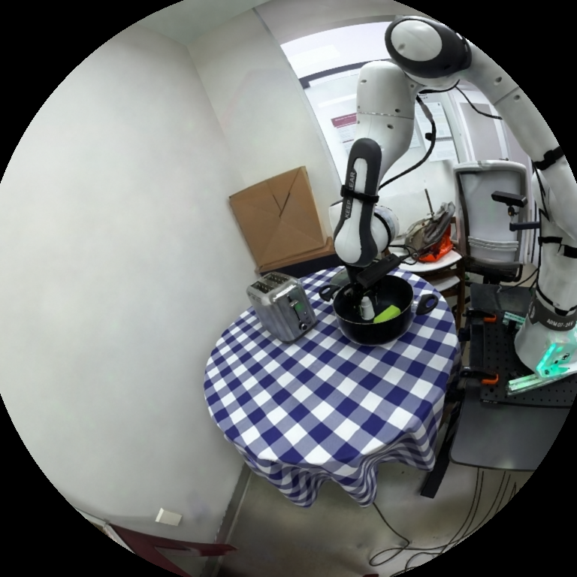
How much distance separates the camera from the rucksack located at (418, 240)? Use mm.

1156

In this picture, how far from the camera is pixel (125, 391)? Use mm.

496

What's the camera depth reading for pixel (238, 296)? Use mm.

1245

